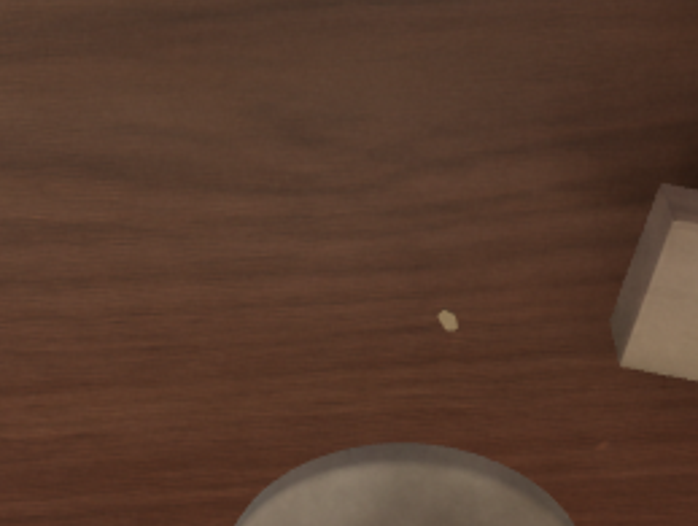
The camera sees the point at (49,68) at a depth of 0.229 m.
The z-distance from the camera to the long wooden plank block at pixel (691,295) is 0.193 m.
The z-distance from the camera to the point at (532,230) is 0.239 m.
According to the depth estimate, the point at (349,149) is 0.233 m from the camera.
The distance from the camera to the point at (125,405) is 0.266 m.
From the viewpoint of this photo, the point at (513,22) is 0.218 m away.
